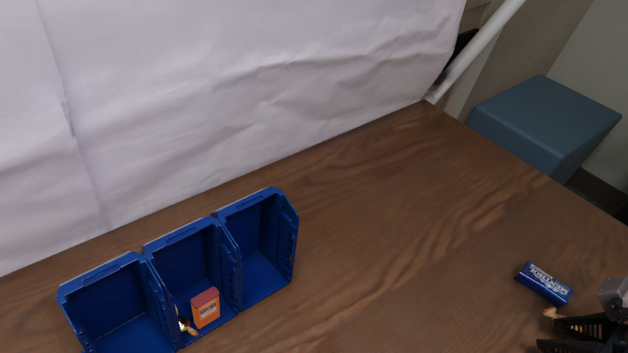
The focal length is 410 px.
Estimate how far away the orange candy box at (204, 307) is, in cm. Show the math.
Physical size ≈ 4.3 cm
Opposite edges: (192, 315), (219, 299)
Apparent size = √((219 - 192)² + (315 - 299)²) = 31 px
Depth = focal length · physical size / apparent size = 410 · 4.3 / 31 = 56.9 cm
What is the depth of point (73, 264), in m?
0.642
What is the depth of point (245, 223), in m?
0.612
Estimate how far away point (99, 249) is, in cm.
66.5
